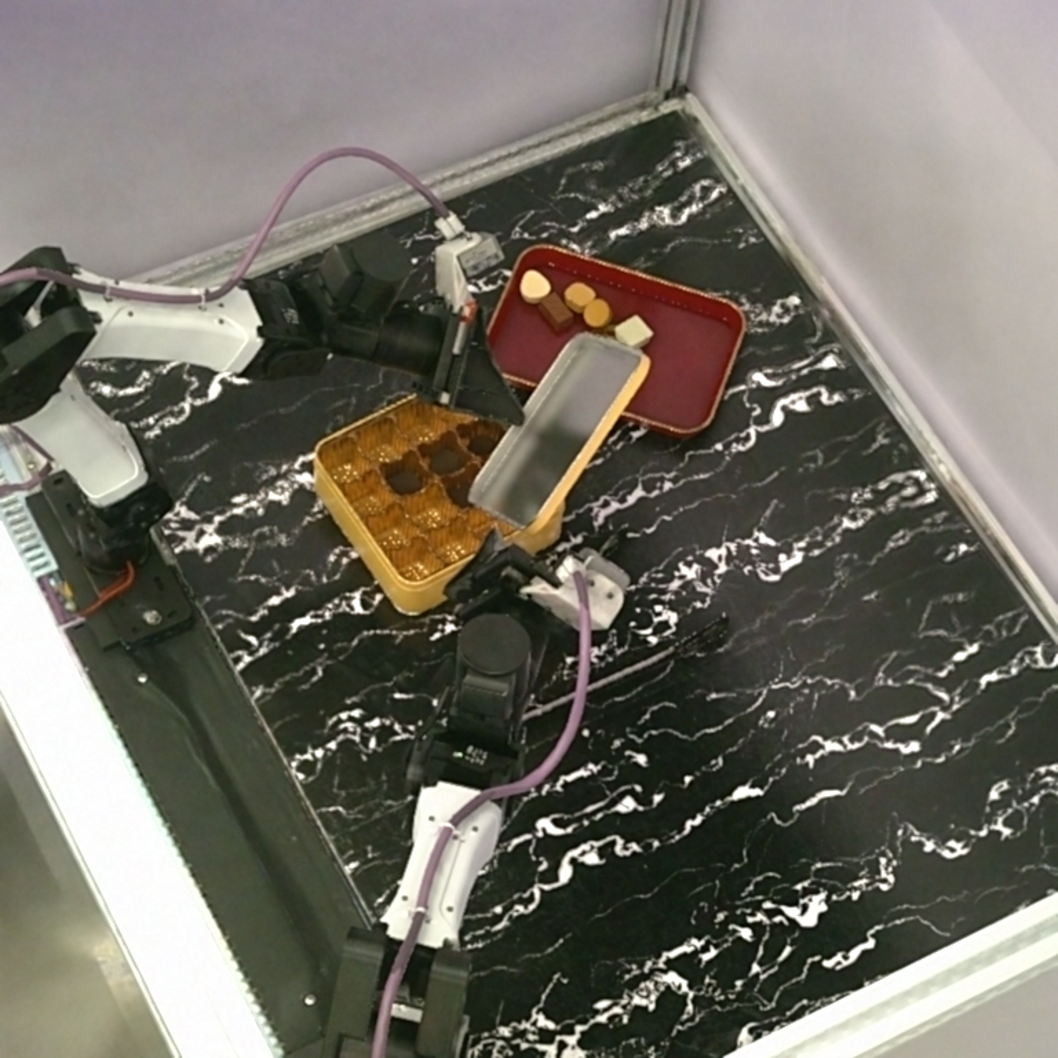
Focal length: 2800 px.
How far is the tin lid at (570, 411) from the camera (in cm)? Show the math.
True size: about 19.2 cm
Edge pixels: (498, 520), (619, 340)
Size in pixels = sqrt((619 - 498)^2 + (520 - 340)^2) = 217 px
Distance = focal length * true size / size in pixels = 2800 * 19.2 / 217 = 247.7 cm
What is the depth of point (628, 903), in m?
2.49
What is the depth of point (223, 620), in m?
2.62
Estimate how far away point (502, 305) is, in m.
2.79
